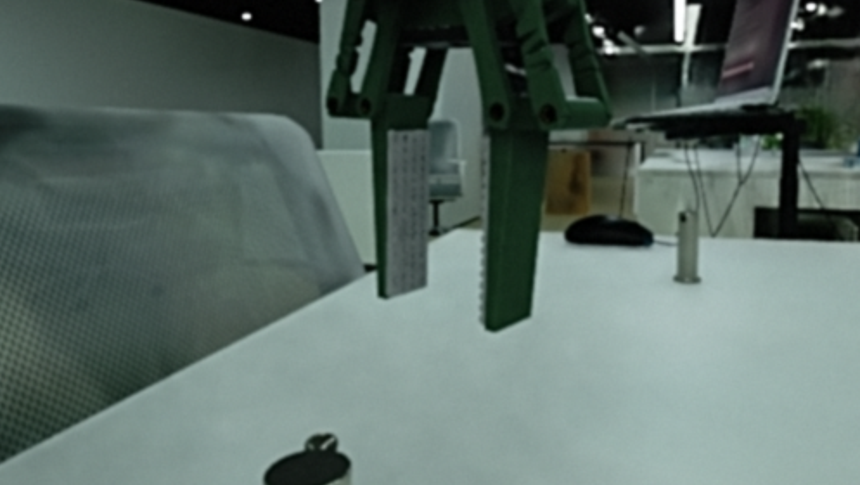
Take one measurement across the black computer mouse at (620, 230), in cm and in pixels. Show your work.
Actual size ~ 10.4 cm
Edges: (565, 229), (650, 231)
Size in the image = sqrt((650 - 565)**2 + (231 - 229)**2) = 85 px
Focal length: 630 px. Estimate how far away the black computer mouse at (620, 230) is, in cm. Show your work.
Distance from the camera = focal length * actual size / size in the image = 630 * 10.4 / 85 = 77.1 cm
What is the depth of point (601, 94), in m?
0.215
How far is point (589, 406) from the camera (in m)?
0.327
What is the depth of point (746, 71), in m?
1.022
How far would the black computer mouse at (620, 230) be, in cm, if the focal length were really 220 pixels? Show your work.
Distance from the camera = focal length * actual size / size in the image = 220 * 10.4 / 85 = 26.9 cm
